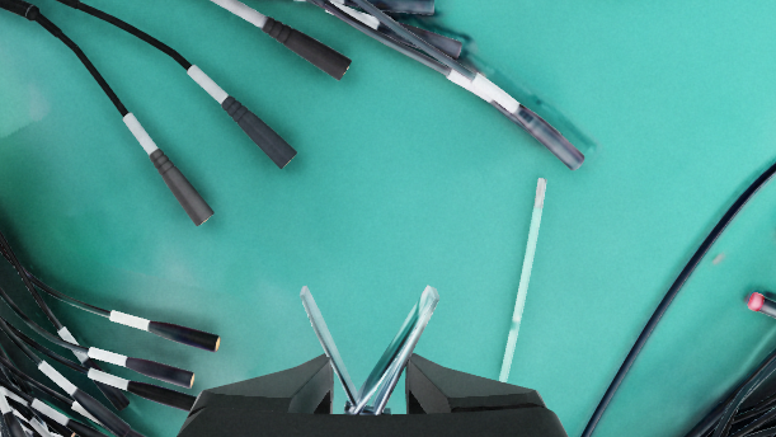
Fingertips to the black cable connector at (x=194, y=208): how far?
9.8 centimetres
